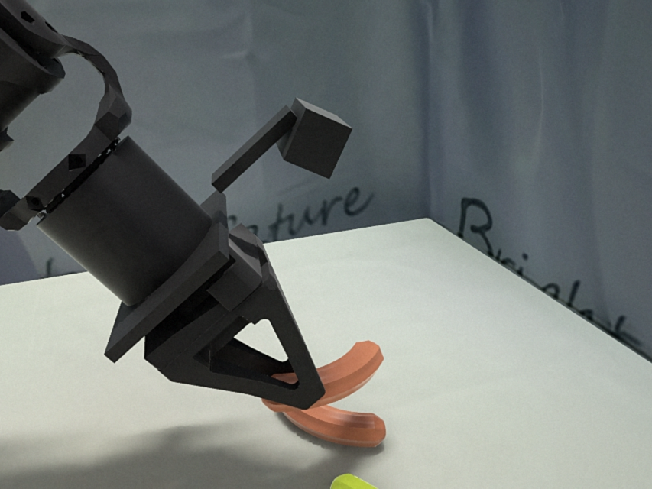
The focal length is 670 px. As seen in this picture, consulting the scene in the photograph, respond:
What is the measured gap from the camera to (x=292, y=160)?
0.289 m

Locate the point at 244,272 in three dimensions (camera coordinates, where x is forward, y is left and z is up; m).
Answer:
(0.286, 0.035, -0.012)

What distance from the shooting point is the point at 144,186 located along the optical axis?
287 millimetres

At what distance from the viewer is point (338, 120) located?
29.9 cm

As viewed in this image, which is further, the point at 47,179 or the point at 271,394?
the point at 271,394

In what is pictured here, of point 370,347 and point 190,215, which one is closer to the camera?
point 190,215

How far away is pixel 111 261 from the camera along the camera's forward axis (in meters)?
0.286

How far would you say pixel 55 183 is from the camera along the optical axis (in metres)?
0.268

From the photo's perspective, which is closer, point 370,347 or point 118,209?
point 118,209

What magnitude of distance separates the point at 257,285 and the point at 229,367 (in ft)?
0.179

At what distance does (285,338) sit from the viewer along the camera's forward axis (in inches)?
12.35

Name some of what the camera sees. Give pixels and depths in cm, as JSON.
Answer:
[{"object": "orange curved cylinder", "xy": [357, 366], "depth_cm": 35.7}]

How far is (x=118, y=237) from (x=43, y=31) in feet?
0.287

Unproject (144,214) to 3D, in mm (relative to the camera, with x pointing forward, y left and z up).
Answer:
(284, 77, 13)

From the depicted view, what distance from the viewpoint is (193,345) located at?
296 millimetres

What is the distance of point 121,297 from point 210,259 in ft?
0.200

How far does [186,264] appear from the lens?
0.939 feet

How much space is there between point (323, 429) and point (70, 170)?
0.212 metres
